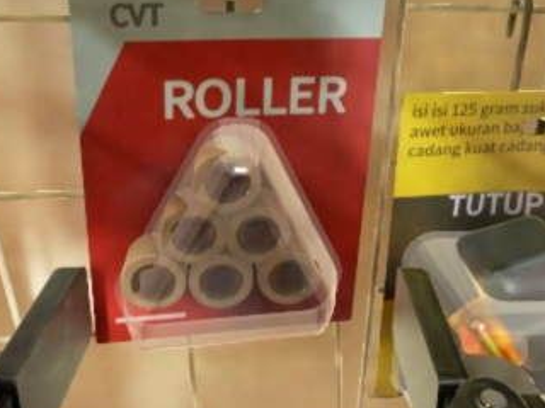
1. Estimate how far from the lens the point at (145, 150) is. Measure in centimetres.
14.2 centimetres
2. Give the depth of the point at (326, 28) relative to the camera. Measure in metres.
0.130 metres
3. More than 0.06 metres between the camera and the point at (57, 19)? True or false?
True
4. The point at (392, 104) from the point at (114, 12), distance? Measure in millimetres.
79 millimetres
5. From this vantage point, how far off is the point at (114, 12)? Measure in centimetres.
12.2 centimetres
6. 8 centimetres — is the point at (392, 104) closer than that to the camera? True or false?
False
